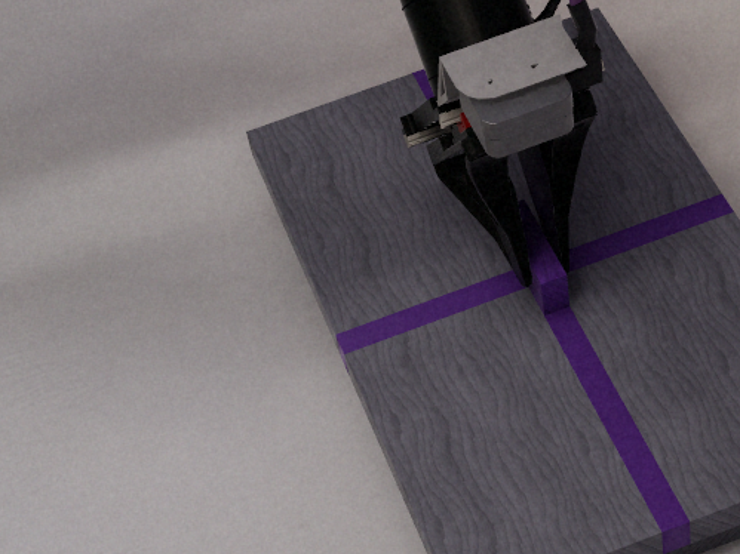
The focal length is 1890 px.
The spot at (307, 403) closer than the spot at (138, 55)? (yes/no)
Yes.

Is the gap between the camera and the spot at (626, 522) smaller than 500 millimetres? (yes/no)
No.

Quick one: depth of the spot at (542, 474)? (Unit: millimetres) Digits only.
898

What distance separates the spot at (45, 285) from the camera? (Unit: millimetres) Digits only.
1074

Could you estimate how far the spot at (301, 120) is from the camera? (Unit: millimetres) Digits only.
1069

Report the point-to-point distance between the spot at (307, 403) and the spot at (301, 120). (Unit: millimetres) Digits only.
172

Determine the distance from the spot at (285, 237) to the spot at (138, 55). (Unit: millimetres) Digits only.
190

